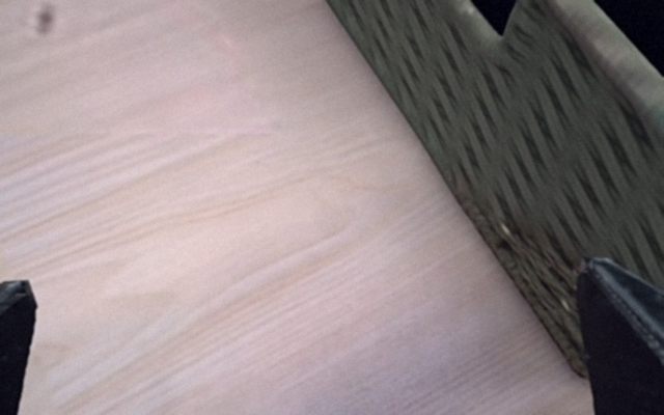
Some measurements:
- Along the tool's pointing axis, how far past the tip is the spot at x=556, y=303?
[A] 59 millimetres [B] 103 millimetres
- B
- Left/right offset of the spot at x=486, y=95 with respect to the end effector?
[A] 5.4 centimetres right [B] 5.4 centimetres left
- A
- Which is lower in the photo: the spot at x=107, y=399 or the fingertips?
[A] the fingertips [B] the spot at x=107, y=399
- B
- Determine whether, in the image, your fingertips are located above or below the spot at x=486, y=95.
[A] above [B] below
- B
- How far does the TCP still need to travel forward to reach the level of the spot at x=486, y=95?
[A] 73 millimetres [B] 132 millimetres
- B
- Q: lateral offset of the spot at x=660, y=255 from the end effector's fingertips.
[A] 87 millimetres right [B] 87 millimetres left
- A
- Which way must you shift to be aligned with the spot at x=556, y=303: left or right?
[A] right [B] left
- A
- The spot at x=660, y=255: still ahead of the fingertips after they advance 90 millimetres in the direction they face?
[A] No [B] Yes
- A
